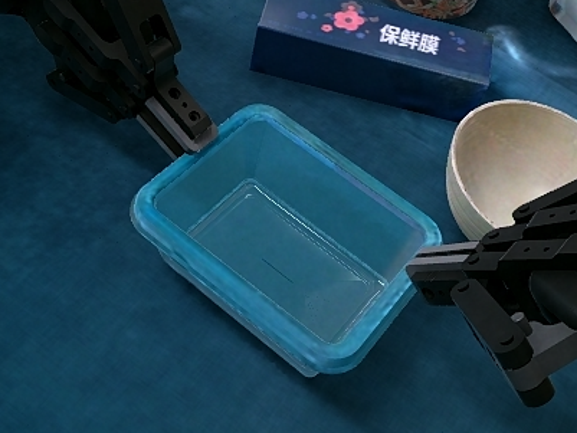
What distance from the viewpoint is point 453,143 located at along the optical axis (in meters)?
0.45

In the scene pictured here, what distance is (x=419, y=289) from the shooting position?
335 millimetres

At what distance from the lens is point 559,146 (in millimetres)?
497

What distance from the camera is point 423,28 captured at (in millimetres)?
527

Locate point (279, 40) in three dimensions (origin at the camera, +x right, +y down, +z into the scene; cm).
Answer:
(-0.6, -11.7, 50.4)

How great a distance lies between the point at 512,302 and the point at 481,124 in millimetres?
210

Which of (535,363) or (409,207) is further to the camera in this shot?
(409,207)

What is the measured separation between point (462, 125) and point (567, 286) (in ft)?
0.73

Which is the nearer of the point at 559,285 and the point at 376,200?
the point at 559,285

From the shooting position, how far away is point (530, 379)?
0.803 ft

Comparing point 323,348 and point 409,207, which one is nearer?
point 323,348

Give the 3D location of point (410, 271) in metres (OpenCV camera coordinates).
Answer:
(0.056, 0.025, 0.342)

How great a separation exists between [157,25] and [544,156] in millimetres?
272

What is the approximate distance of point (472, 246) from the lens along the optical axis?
1.051 ft

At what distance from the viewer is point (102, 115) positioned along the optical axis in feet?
1.45

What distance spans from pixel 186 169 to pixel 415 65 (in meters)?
0.19

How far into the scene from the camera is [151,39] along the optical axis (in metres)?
0.41

